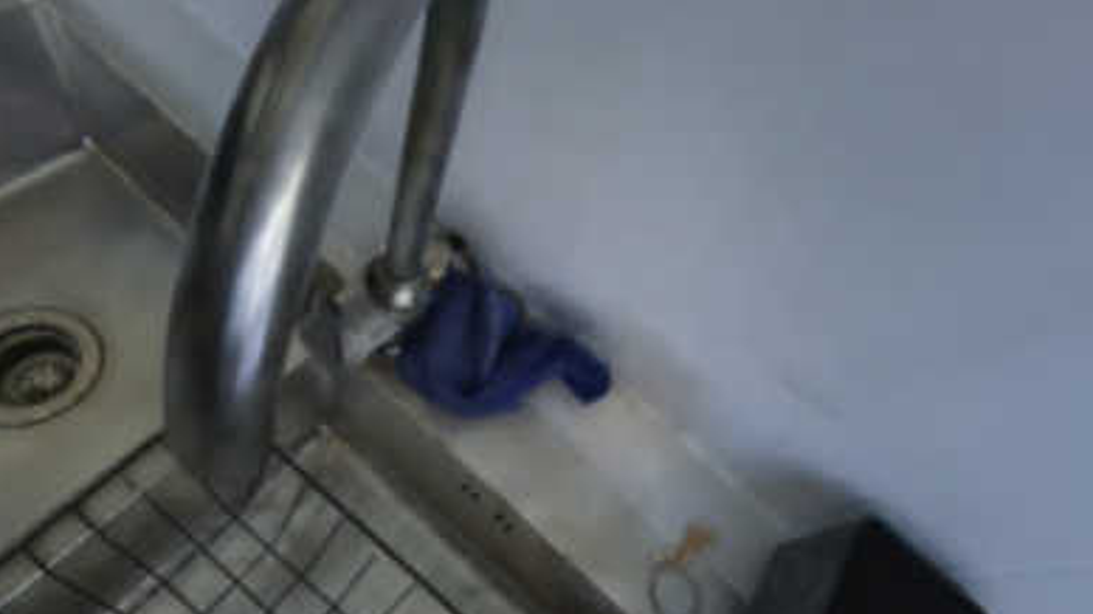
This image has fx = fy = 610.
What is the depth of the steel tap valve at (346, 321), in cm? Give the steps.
Actual span ≈ 5.0 cm
Endpoints: (312, 356), (368, 300)
Span in the image = √((368 − 312)² + (356 − 300)²) = 79 px
Depth = focal length × actual span ÷ span in the image = 610 × 5.0 ÷ 79 = 38.6 cm
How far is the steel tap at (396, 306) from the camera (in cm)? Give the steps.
Actual span ≈ 3.8 cm
Endpoints: (369, 299), (422, 314)
Span in the image = √((422 − 369)² + (314 − 299)²) = 55 px
Depth = focal length × actual span ÷ span in the image = 610 × 3.8 ÷ 55 = 42.1 cm
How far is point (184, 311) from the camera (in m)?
0.112
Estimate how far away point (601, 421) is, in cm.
48.3
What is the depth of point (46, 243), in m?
0.587
